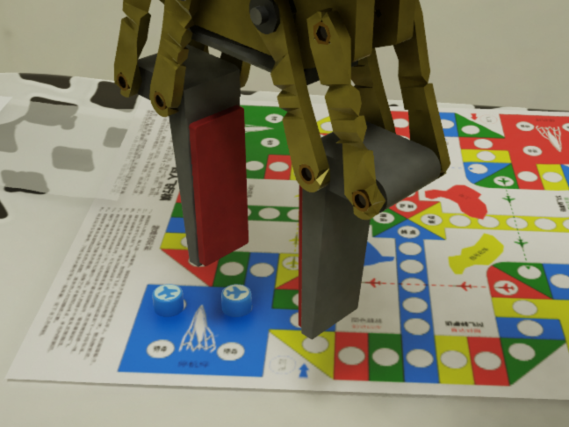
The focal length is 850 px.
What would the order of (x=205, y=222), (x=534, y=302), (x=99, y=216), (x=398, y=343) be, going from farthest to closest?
(x=99, y=216)
(x=534, y=302)
(x=398, y=343)
(x=205, y=222)

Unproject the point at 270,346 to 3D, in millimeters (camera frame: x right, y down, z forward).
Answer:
(-5, 52, 332)

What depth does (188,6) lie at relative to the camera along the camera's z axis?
0.245 m

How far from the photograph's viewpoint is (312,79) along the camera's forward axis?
231 mm

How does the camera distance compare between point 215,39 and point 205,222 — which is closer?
point 215,39

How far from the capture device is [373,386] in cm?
31.3

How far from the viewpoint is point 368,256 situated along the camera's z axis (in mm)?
383

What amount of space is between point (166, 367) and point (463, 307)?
124 mm

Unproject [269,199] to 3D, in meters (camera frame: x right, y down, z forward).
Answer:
(-0.008, -0.007, 0.424)

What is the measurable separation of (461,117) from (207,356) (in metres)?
0.242

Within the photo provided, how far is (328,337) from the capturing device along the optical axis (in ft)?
1.102

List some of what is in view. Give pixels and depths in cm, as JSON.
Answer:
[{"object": "clear plastic packaging", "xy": [18, 155], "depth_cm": 45.6}]

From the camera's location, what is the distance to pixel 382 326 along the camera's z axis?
1.120 feet

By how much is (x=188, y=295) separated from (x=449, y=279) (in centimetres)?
11.2

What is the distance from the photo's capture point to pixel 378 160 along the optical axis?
0.231m

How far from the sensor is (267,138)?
47.9 centimetres

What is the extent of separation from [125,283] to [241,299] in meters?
0.055

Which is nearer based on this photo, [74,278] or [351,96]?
[351,96]
